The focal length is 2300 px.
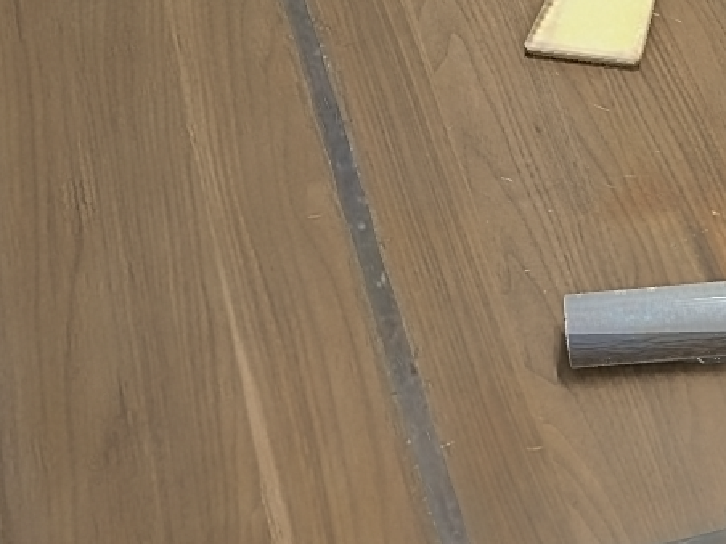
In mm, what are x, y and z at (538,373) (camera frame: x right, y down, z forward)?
(111, 63, 1449)

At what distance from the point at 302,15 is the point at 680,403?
1.514 feet

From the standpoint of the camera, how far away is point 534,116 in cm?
159.4

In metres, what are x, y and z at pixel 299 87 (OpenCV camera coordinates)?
(-0.046, -0.133, 1.652)

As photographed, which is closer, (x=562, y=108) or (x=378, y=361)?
(x=378, y=361)

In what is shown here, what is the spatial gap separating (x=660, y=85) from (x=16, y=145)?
0.464 m

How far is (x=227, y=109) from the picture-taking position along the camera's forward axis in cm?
165.0

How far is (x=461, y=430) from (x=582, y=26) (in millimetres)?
347

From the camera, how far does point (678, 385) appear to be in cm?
142.4

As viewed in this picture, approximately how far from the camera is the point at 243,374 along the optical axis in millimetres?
1489

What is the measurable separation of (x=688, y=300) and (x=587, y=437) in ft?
0.341

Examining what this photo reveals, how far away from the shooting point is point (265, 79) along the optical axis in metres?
1.664

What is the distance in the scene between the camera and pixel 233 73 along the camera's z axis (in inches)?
65.90

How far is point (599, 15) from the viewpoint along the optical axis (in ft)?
5.341

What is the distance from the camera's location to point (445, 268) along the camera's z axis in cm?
151.8
